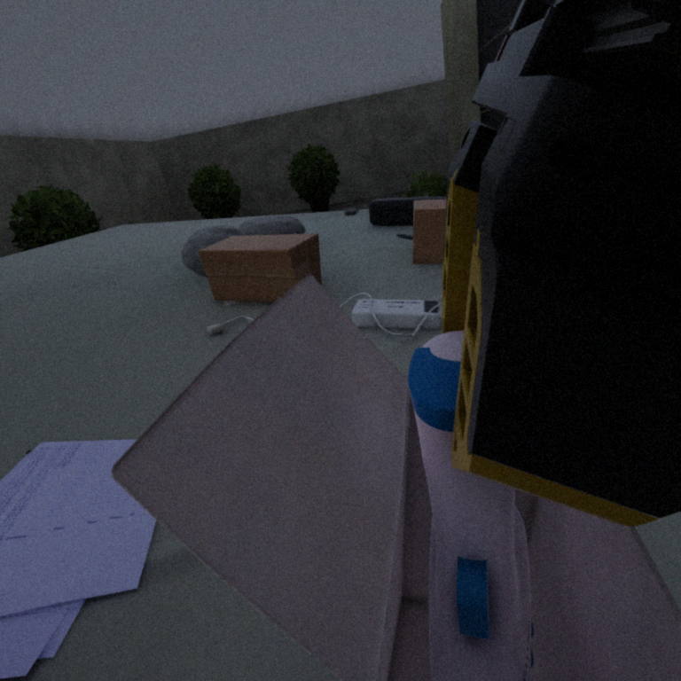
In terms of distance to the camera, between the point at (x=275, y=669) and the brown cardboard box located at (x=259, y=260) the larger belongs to the brown cardboard box located at (x=259, y=260).
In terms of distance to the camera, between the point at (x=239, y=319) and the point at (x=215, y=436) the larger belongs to the point at (x=239, y=319).
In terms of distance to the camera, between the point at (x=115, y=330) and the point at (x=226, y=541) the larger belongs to the point at (x=115, y=330).
